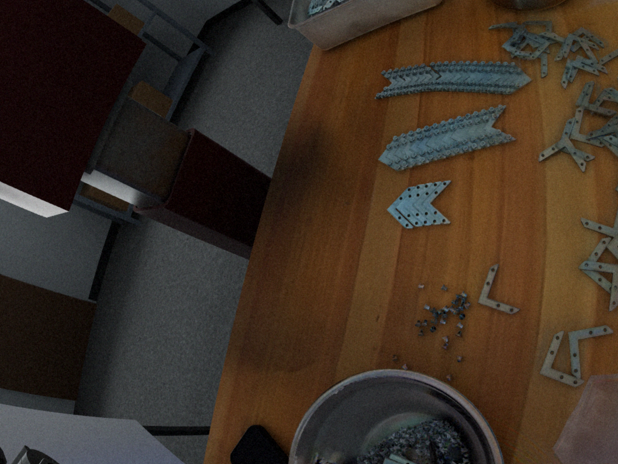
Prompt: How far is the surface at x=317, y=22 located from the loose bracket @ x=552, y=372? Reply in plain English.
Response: From the surface at x=317, y=22 to the loose bracket @ x=552, y=372 it is 584 millimetres.

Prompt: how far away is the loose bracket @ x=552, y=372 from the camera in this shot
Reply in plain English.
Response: The loose bracket @ x=552, y=372 lies at roughly 250 millimetres from the camera.

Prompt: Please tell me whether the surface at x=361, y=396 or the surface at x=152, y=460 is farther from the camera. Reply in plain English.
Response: Measured from the camera, the farther of the surface at x=361, y=396 and the surface at x=152, y=460 is the surface at x=152, y=460.

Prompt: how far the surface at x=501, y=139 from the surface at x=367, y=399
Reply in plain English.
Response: The surface at x=367, y=399 lies at a distance from the surface at x=501, y=139 of about 302 millimetres.

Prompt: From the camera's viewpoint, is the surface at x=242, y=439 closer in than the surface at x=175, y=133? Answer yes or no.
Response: yes

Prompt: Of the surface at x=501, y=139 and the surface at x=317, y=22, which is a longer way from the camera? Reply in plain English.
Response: Out of the surface at x=501, y=139 and the surface at x=317, y=22, the one further from the camera is the surface at x=317, y=22.

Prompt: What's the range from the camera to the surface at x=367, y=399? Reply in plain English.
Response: The photo places the surface at x=367, y=399 at a depth of 313 millimetres.

